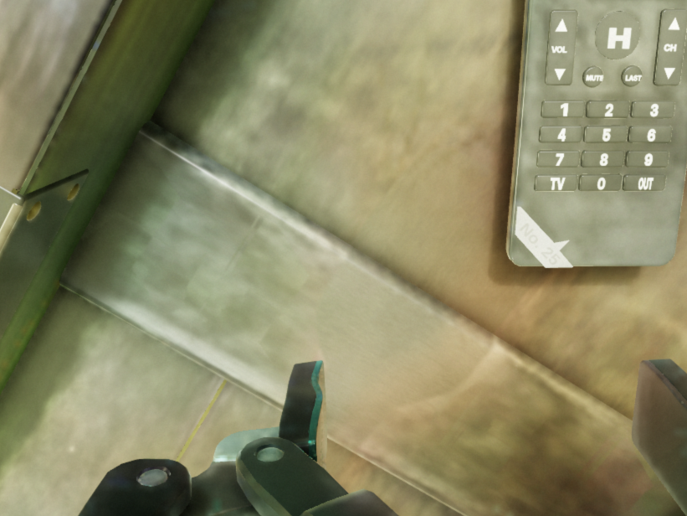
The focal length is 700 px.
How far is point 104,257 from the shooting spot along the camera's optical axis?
0.812 ft

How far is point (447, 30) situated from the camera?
0.231 m

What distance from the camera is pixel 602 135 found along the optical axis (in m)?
0.215

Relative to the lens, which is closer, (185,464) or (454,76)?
(454,76)

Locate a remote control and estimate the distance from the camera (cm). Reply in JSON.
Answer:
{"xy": [608, 134], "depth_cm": 21.5}

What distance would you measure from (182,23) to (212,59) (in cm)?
2.9

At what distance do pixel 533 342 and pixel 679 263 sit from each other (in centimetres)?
5.9

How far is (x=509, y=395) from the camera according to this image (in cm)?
26.0

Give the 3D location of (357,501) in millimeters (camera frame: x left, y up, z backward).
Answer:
(-2, -34, -96)

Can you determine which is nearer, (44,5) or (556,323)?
(44,5)

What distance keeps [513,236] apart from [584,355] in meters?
0.069

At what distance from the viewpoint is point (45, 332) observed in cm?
26.4

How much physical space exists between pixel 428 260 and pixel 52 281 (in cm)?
13.3

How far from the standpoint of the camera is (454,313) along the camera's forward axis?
0.255 metres

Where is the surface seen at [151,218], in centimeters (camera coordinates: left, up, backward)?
(6.7, 1.4, -24.3)

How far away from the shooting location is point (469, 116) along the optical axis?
0.239 m

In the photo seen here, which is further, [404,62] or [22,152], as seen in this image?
[404,62]

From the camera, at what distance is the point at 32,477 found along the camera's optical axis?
0.282m
